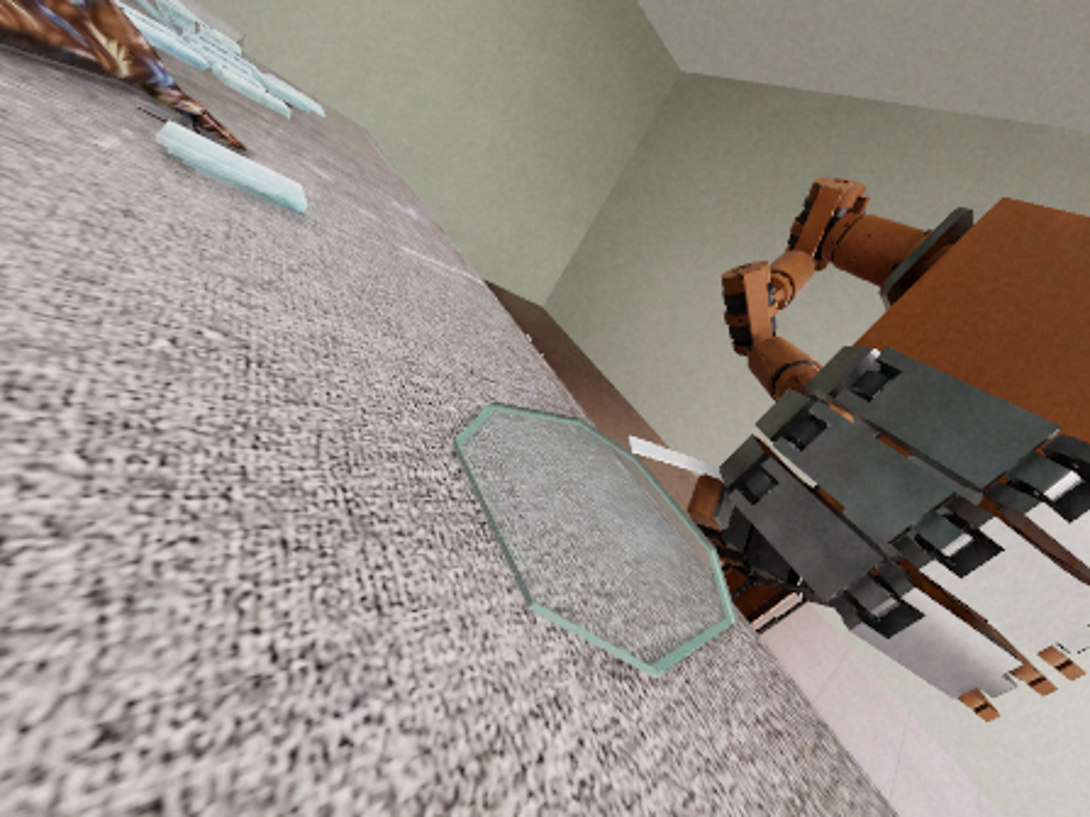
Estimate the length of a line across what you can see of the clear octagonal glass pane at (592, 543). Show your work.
Real size ≈ 13.6 cm
Endpoints: (482, 412), (687, 655)
Apparent size = sqrt((687 - 482)^2 + (655 - 412)^2) = 318 px
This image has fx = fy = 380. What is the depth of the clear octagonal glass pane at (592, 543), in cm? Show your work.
Depth = focal length * real size / apparent size = 380 * 13.6 / 318 = 16.3 cm
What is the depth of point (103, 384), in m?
0.10
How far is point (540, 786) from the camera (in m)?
0.09
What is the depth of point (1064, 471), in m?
0.13
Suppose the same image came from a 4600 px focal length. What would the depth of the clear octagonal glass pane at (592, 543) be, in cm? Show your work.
Depth = focal length * real size / apparent size = 4600 * 13.6 / 318 = 196.7 cm
